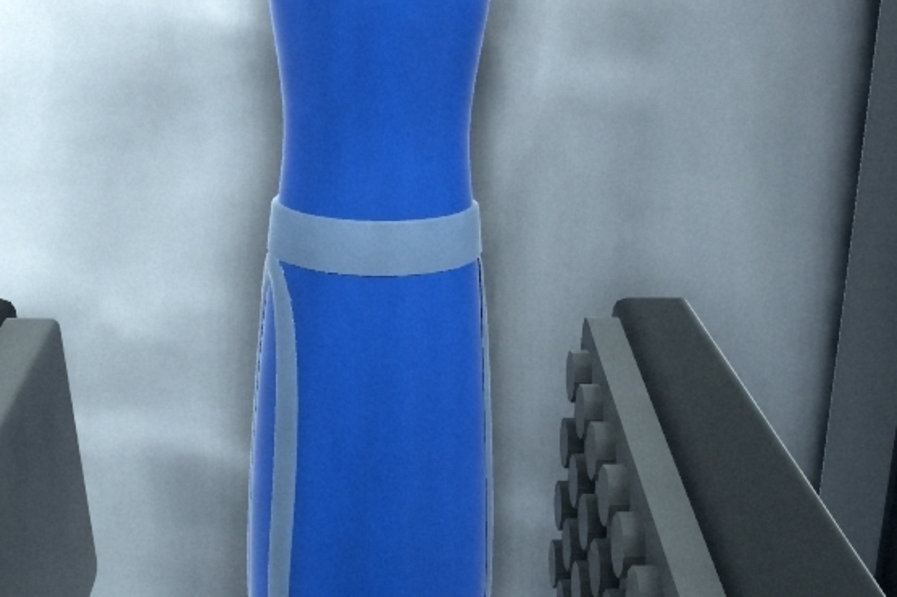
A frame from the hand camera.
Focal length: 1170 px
horizontal and vertical fingertip correction for the spot at (388, 66) - 0.2 in right, 0.8 in up
horizontal and vertical fingertip correction for the spot at (142, 33) - 0.7 in left, 0.7 in up
horizontal and vertical fingertip correction for the spot at (237, 542) - 0.4 in left, 1.2 in down
end effector to the spot at (388, 66) axial - 0.7 in
remaining stroke from fingertips to the blue screwdriver at pixel (379, 373) - 0.5 in
the spot at (237, 542) ahead of fingertips along the tool axis - 1.2 in
